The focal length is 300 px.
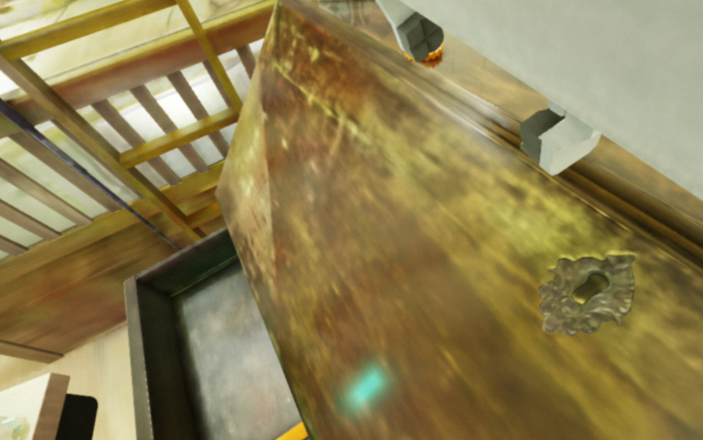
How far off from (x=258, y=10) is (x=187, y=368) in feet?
2.848

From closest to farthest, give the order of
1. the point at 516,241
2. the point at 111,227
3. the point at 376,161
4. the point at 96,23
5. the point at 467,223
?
the point at 516,241, the point at 467,223, the point at 376,161, the point at 96,23, the point at 111,227

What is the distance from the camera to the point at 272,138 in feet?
1.329

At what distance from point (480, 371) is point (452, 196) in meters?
0.113

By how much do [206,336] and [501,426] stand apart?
1.708 feet

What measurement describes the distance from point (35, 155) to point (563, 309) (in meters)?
1.190

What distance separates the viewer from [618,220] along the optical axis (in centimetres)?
13.5

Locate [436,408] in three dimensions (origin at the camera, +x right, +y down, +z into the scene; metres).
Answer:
(0.060, 0.131, 0.198)

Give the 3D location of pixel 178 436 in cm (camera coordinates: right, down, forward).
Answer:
(-24.0, 30.4, 41.8)

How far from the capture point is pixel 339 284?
28.4 cm

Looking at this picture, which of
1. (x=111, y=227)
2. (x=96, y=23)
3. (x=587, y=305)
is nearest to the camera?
(x=587, y=305)

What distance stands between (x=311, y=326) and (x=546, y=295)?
0.751 feet

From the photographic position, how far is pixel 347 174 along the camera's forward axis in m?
0.286

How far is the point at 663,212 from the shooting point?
0.432 ft

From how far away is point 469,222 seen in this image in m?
0.190

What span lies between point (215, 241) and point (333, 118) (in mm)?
386

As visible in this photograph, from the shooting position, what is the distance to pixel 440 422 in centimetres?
19.5

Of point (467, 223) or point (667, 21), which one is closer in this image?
point (667, 21)

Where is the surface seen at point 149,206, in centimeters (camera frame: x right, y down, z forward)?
(-69.7, -4.4, 106.8)

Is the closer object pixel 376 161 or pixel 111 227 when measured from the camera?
pixel 376 161

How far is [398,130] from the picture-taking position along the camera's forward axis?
0.242 m

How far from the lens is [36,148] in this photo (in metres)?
0.828
